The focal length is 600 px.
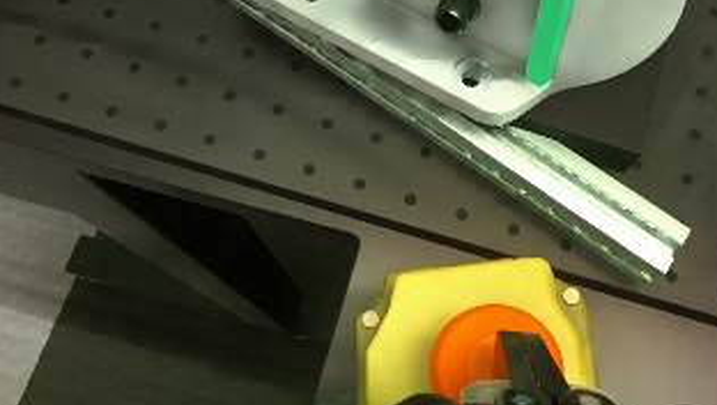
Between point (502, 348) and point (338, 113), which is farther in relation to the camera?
point (338, 113)

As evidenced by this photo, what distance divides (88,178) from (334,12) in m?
0.18

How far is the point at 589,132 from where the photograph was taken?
24.8 centimetres

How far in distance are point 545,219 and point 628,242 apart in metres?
0.04

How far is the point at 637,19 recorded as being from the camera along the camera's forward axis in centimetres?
23.1

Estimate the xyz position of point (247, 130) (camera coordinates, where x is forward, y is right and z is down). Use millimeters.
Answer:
(298, -53, -35)

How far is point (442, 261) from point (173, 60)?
0.17m

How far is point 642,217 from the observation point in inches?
9.65

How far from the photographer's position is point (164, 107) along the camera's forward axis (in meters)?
0.30

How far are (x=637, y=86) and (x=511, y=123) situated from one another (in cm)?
5.8

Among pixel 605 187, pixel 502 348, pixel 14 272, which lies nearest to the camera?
pixel 502 348

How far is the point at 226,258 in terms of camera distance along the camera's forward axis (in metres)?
0.61

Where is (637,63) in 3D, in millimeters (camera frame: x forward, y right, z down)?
(257, 125, -62)

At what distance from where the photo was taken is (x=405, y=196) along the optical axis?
0.926ft

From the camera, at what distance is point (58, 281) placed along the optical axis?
1174mm

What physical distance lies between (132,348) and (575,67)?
106.2 cm

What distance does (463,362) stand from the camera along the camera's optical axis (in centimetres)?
17.9

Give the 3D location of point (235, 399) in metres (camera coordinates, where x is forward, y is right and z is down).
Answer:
(1.082, -0.216, 0.351)

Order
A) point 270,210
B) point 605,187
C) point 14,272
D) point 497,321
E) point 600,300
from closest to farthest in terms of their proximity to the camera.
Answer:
point 497,321, point 605,187, point 600,300, point 270,210, point 14,272

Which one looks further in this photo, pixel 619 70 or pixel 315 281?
pixel 315 281

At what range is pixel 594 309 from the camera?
0.27 m

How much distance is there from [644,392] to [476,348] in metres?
0.13

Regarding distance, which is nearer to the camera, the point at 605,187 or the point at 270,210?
the point at 605,187
